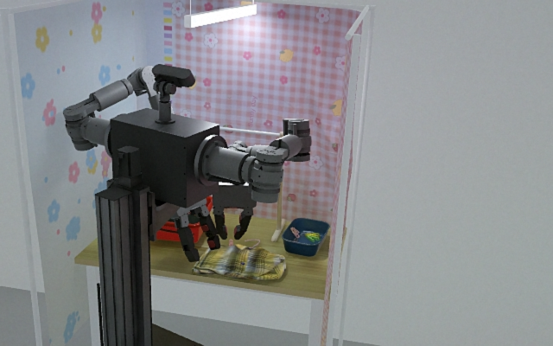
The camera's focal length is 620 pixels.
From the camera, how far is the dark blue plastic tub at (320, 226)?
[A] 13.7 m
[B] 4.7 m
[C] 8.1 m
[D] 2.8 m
D
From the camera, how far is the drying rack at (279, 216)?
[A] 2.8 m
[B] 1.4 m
A
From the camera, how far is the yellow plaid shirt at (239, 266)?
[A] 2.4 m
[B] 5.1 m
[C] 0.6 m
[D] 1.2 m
A
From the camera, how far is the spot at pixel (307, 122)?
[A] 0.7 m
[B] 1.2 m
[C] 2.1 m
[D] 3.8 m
C
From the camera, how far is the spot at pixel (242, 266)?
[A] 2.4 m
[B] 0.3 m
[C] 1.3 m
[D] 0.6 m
A
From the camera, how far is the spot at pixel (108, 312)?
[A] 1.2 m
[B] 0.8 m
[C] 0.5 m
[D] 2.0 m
D
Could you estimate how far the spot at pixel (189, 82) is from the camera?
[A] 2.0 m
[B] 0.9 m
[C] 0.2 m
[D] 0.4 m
A
